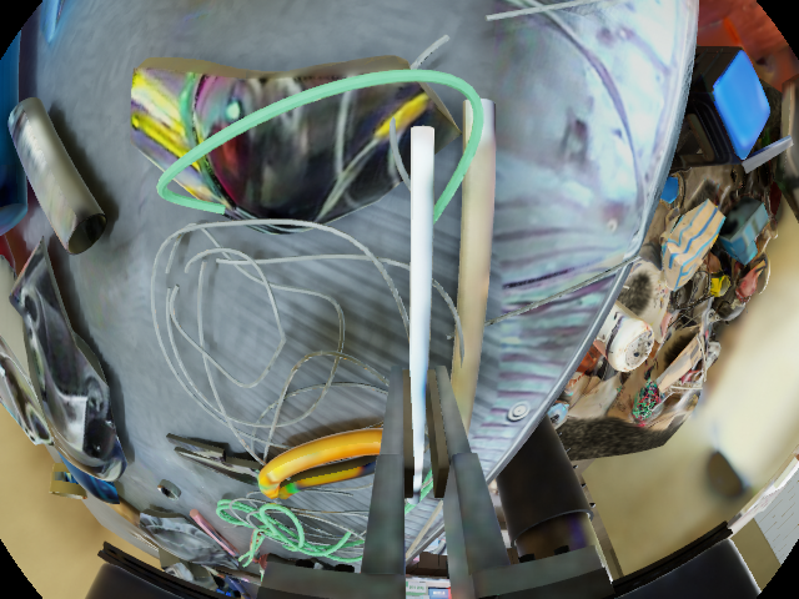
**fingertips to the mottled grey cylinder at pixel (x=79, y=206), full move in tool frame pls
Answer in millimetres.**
Left: 190 mm, up: 87 mm, forward: 21 mm

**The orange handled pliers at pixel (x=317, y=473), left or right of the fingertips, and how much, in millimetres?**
Left: 67 mm

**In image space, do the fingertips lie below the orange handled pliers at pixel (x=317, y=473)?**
No

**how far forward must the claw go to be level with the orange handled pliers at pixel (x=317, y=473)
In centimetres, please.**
Around 3.4 cm

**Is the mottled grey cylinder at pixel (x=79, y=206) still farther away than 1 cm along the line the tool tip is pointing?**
Yes

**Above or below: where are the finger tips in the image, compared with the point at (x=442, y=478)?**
Above

